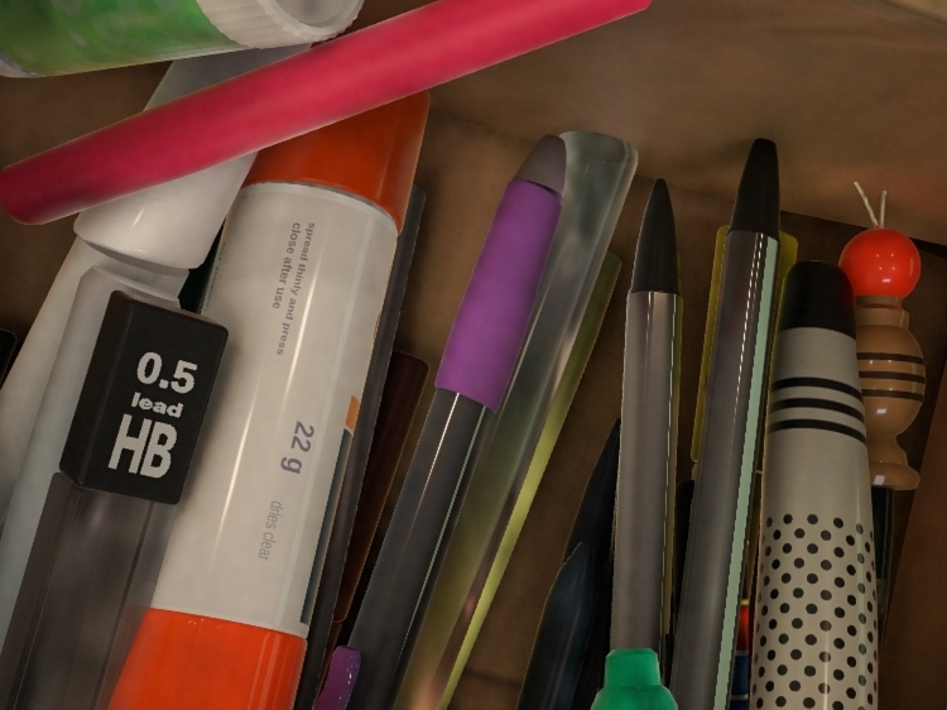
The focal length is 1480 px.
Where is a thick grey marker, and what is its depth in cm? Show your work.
Location: (802, 547)
Edges: (761, 485), (869, 485)
Apparent size = 869 - 761 = 108 px
Actual size ≈ 1.6 cm
Distance = focal length × actual size / apparent size = 1480 × 1.6 / 108 = 21.9 cm
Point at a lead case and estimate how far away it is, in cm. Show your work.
Location: (105, 584)
Edges: (20, 588), (141, 623)
Apparent size = √((141 - 20)² + (623 - 588)²) = 126 px
Actual size ≈ 1.6 cm
Distance = focal length × actual size / apparent size = 1480 × 1.6 / 126 = 18.8 cm
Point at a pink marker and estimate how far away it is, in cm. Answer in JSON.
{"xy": [416, 54], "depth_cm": 17.0}
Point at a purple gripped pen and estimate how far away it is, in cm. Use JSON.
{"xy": [509, 240], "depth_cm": 21.9}
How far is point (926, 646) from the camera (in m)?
0.243
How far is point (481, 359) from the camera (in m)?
0.214
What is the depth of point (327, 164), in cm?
21.3
